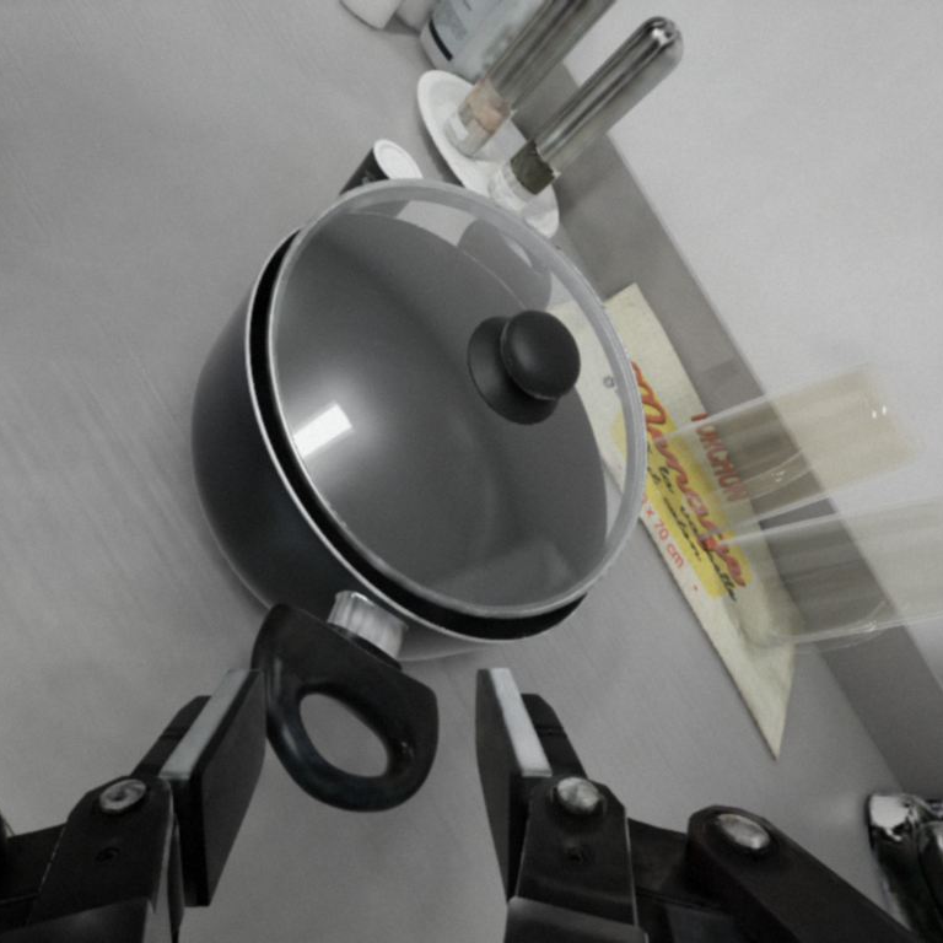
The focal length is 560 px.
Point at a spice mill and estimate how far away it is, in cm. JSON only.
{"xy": [472, 111], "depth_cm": 60.7}
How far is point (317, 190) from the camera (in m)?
0.461
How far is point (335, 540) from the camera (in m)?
0.343
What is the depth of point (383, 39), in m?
0.635
